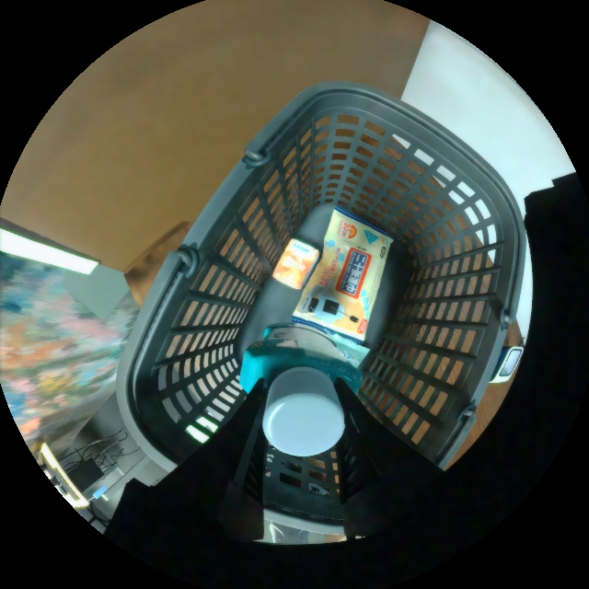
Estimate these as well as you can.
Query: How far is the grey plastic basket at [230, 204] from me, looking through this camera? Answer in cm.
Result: 14.4 cm
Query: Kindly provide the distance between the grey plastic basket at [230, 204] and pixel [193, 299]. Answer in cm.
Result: 8.3 cm
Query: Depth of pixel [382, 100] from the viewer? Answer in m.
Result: 0.148 m
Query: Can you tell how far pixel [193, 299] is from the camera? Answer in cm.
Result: 16.4 cm
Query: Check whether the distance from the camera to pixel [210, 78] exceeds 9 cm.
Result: yes
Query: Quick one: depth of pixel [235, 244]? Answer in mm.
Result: 186 mm
